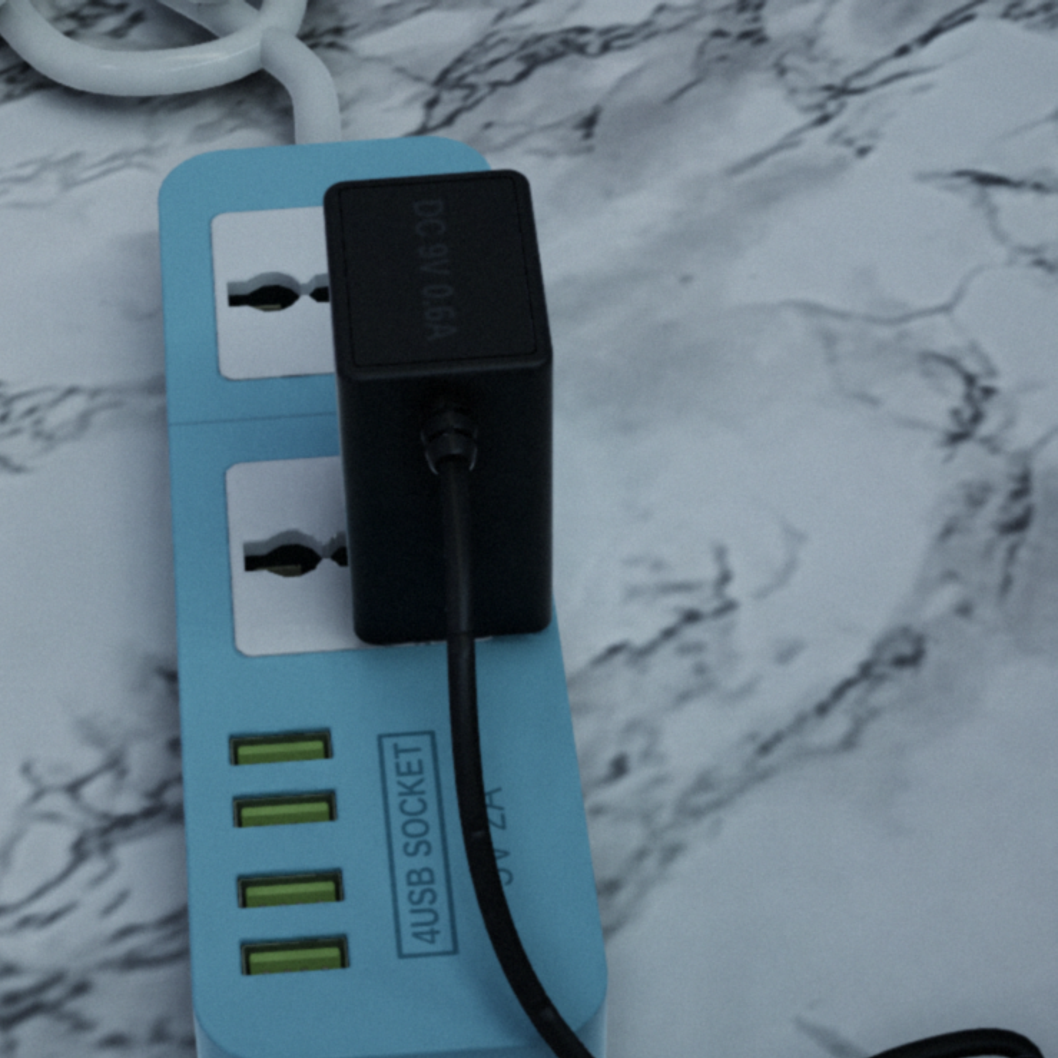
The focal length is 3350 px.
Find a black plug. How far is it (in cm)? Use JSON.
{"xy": [415, 278], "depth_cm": 40.0}
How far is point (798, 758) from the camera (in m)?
0.45
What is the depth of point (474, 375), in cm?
39.1
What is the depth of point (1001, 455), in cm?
48.8
